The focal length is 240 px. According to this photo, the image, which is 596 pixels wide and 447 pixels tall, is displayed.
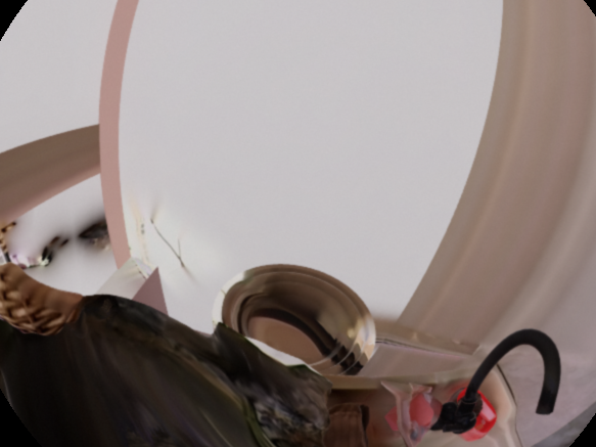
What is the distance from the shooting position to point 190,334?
0.24m

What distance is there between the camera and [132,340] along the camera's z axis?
0.781 ft

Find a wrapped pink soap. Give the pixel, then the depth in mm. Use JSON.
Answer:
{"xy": [421, 415], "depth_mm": 287}

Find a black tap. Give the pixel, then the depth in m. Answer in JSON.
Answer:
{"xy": [451, 414], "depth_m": 0.276}

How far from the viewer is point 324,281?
67.4 cm

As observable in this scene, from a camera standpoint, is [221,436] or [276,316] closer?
[221,436]

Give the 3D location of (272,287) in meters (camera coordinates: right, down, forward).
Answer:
(-0.070, 0.174, 0.639)

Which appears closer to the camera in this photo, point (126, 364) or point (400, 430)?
point (126, 364)

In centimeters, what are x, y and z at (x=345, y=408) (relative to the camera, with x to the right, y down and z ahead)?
(6.5, 27.0, 27.6)

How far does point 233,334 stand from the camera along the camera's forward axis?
289mm

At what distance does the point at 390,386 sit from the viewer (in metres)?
0.33

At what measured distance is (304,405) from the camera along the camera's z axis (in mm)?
191

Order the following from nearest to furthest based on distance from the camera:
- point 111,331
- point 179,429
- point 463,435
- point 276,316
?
point 179,429
point 111,331
point 463,435
point 276,316

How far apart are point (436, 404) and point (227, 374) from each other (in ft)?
1.23

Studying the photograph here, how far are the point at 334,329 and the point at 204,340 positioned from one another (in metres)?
0.41

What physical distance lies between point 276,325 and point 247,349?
30.1 cm

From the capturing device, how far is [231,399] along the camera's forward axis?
180 millimetres

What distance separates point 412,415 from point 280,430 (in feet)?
0.91

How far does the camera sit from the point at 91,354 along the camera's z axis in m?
0.19
